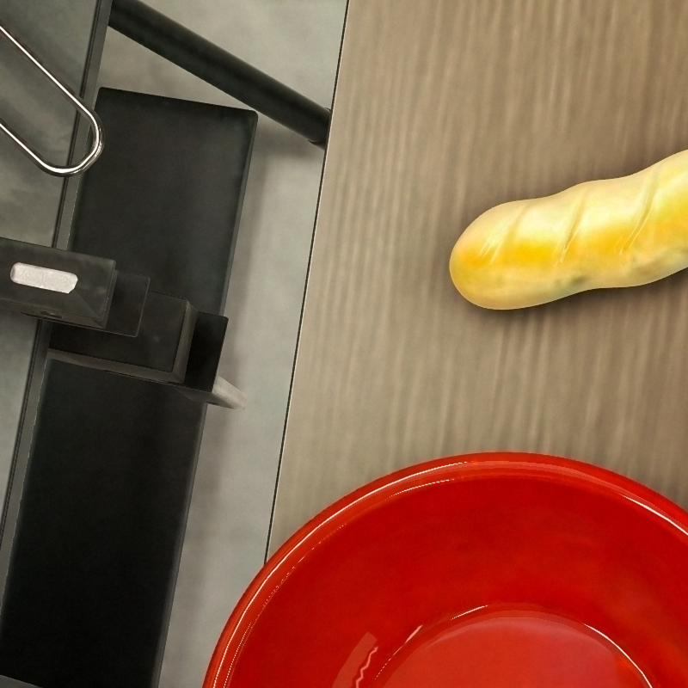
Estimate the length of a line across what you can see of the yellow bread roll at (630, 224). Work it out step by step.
Physical size ~ 2.9 cm
Edge pixels: (620, 178), (644, 283)
Size in the image = sqrt((644 - 620)**2 + (283 - 178)**2) = 108 px
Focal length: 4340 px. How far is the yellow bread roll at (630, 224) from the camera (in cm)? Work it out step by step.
Depth = focal length * physical size / size in the image = 4340 * 2.9 / 108 = 116.5 cm
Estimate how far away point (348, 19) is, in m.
1.202
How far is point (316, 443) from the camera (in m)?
1.185
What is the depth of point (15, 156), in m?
1.196
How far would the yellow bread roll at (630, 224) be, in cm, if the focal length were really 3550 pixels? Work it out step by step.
Depth = focal length * physical size / size in the image = 3550 * 2.9 / 108 = 95.3 cm
